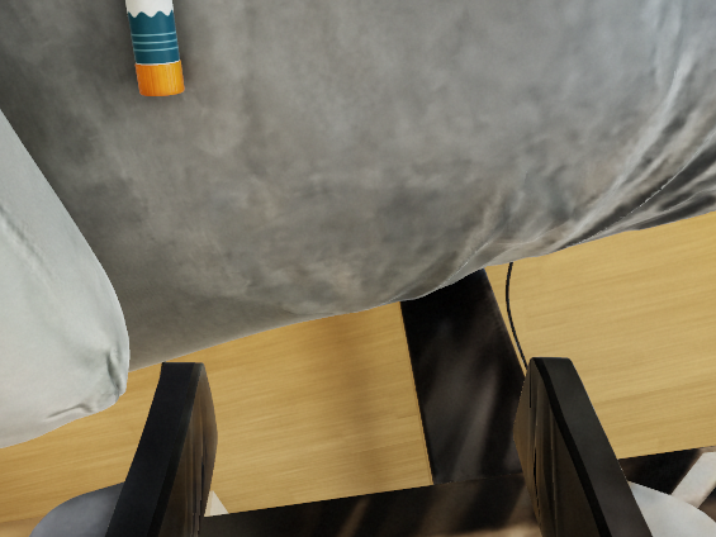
- how far the glue stick at x=147, y=12 from the surface at x=453, y=370
Use centimeters. A rough figure will do. Digits only.
= 37
- how far the surface at x=161, y=535 from the surface at x=25, y=384
Use centimeters. A rough figure will do. Digits only.
= 30
- how far the surface at x=62, y=323 from the surface at x=203, y=446
Use centimeters. A rough figure will do. Digits only.
= 28
- how far the surface at x=109, y=384 from the surface at x=492, y=467
Use centimeters. A rough figure will do. Digits only.
= 29
- How far does the camera sit from the glue stick at x=147, y=12 (centimeters)? A rough figure will do. Digits only.
= 35
- Estimate the distance between the camera and the surface at x=25, y=384. Use centimeters. A rough figure will do. Digits only.
= 33
- does the surface at x=492, y=467 exceed 90 cm in distance from the camera
Return a boolean.
= false
